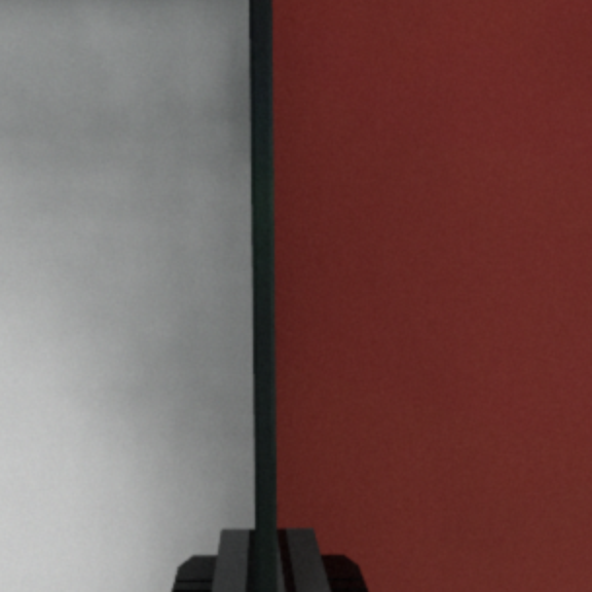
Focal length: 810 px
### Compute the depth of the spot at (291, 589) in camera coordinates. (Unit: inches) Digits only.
4.7

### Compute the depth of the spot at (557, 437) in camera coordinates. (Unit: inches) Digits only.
9.1

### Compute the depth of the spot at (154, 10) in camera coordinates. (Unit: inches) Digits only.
6.7

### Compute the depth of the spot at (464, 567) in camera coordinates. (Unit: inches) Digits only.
9.1

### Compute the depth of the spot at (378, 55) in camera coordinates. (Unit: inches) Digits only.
8.7

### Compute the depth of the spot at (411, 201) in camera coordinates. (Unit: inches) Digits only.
8.8

